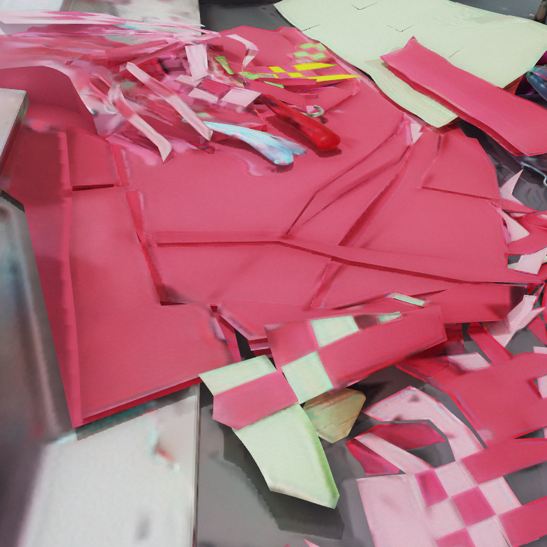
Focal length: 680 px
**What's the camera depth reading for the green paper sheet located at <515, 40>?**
53.7 cm

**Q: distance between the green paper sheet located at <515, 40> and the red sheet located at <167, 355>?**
39.3 cm

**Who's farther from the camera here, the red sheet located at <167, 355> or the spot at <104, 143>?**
the spot at <104, 143>

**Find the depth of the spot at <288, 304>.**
36.3 cm

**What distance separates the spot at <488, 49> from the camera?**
54.9 cm

